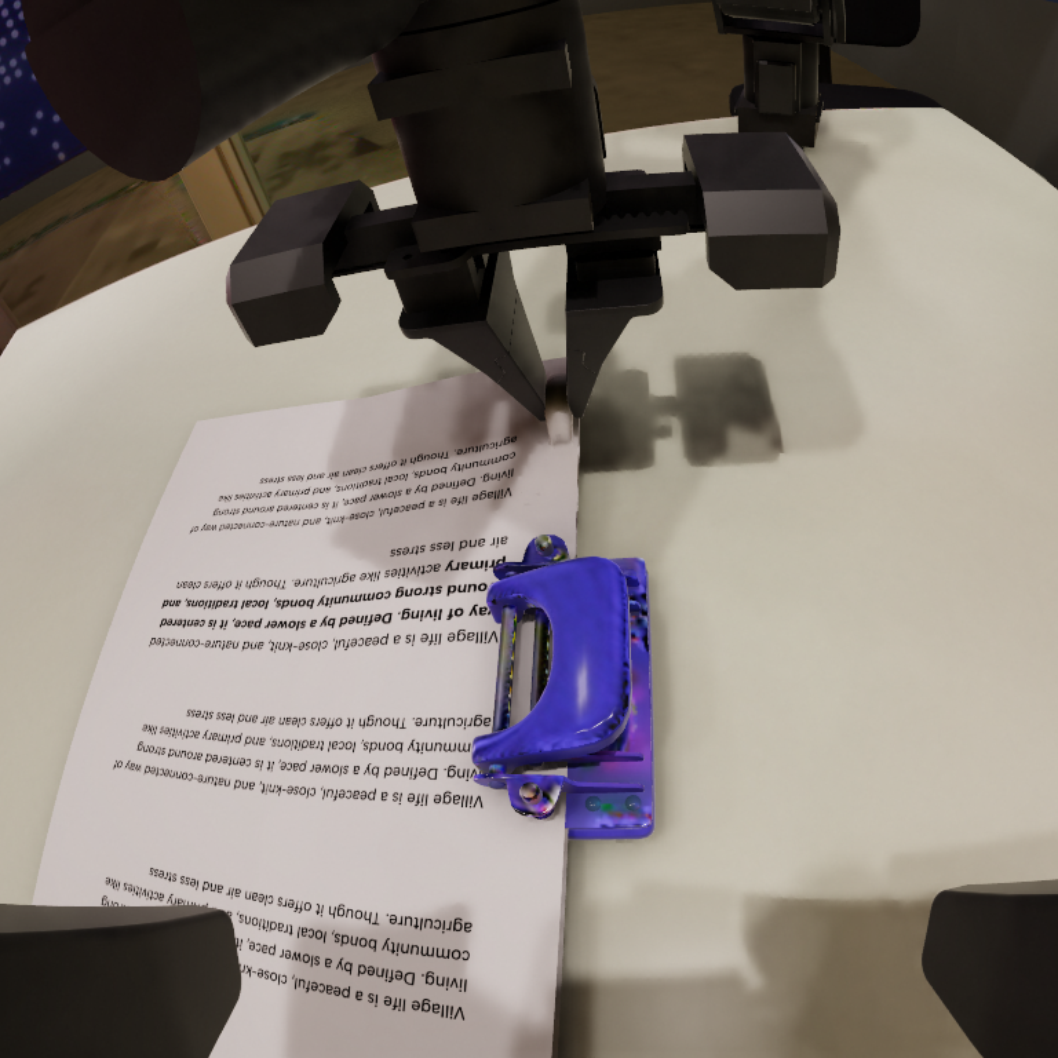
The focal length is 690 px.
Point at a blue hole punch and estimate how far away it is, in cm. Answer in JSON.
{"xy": [609, 754], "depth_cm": 18.8}
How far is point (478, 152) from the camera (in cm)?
15.3
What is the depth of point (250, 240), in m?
0.20
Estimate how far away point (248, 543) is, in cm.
28.0
